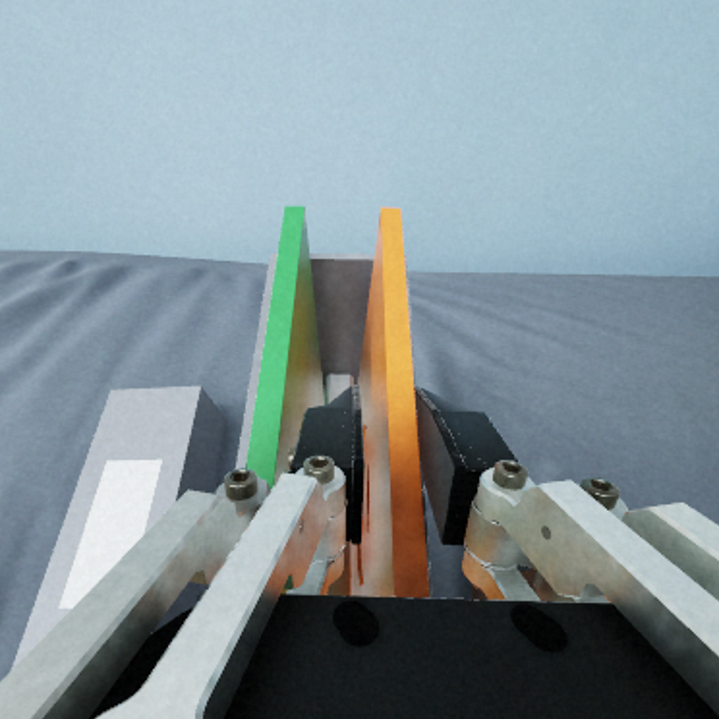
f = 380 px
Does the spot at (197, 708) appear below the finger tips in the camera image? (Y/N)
Y
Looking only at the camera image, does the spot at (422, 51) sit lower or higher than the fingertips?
higher
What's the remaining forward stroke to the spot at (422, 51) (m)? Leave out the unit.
0.318
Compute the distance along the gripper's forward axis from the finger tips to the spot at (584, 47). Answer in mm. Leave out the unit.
309
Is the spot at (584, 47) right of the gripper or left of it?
right
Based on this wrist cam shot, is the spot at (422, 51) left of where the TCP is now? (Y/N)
N
